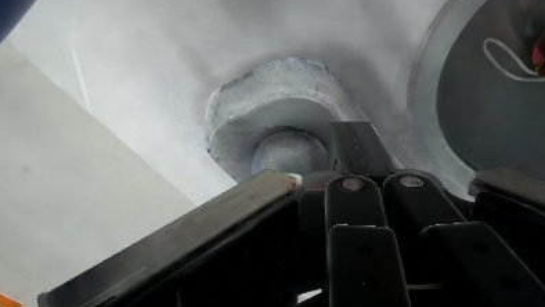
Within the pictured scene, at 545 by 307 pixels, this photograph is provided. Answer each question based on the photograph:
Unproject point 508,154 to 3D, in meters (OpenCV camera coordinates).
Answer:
(0.111, 0.000, 0.284)

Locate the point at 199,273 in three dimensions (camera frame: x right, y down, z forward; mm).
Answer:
(-13, 21, 103)

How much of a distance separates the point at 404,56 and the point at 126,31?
0.338 feet

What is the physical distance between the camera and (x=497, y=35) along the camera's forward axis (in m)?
0.278

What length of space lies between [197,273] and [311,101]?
0.384ft

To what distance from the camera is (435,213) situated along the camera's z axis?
118mm

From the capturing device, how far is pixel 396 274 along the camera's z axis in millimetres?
95

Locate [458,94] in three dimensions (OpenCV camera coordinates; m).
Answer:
(0.086, -0.027, 0.273)

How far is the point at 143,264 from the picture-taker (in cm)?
9.6

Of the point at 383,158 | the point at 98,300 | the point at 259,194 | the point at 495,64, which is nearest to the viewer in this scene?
the point at 98,300

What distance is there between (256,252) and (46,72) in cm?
14.3

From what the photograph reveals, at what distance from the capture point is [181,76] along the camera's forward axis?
0.740 ft

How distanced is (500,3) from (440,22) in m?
0.081

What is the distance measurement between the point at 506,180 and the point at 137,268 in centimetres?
7.7

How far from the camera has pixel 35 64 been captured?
0.727ft

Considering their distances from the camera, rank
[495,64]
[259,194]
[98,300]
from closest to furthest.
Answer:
[98,300] < [259,194] < [495,64]

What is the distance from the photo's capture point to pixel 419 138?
0.816ft

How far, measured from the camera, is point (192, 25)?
0.680 feet

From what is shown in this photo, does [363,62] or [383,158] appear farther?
[363,62]

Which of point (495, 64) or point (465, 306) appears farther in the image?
point (495, 64)

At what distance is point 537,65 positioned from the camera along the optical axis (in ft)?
0.920

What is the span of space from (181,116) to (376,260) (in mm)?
158
